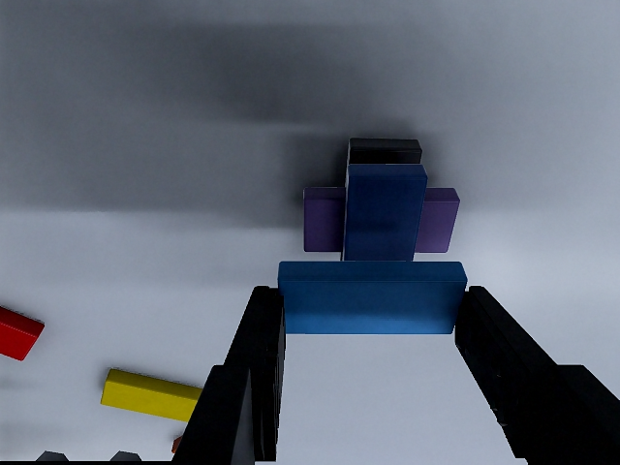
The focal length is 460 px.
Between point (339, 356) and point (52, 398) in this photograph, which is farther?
point (52, 398)

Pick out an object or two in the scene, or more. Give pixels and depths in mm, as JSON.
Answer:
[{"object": "dark blue domino", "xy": [383, 193], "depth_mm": 116}, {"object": "light blue domino", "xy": [387, 307], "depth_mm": 109}, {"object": "yellow domino", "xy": [159, 402], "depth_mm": 201}]

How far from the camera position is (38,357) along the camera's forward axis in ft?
0.636

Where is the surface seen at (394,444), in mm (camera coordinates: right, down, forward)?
(44, 109, 238)

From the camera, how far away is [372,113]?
0.412 feet

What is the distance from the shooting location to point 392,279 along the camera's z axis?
104 mm

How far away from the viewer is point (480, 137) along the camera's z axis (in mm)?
130

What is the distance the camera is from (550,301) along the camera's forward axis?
17.2 centimetres

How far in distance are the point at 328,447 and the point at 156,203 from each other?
164 millimetres

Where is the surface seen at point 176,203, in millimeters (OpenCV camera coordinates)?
(-41, -9, 144)

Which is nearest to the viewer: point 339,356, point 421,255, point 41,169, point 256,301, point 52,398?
point 256,301

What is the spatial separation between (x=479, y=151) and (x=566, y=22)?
0.121 ft

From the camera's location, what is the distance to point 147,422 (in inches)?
8.90

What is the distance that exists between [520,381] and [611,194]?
0.092 m

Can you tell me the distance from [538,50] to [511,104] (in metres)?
0.014

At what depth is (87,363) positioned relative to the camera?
19.6 centimetres

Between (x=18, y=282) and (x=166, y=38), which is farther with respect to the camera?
(x=18, y=282)

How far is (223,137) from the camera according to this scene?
130 millimetres
